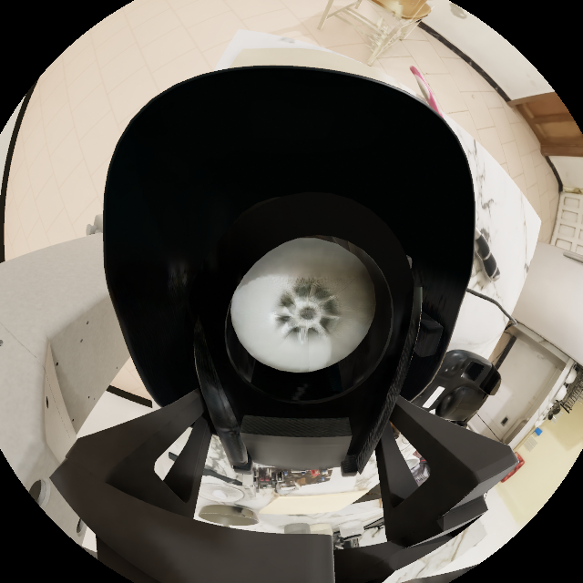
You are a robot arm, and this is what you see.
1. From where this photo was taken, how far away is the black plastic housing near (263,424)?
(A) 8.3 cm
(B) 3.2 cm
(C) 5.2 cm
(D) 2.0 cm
A
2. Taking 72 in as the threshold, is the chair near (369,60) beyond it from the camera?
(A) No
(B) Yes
A
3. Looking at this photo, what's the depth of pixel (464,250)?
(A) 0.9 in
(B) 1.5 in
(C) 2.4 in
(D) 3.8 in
D
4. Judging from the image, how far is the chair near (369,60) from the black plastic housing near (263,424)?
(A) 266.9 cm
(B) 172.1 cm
B
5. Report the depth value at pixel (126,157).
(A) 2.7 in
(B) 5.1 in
A
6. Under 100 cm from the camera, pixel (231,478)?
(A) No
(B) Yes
B
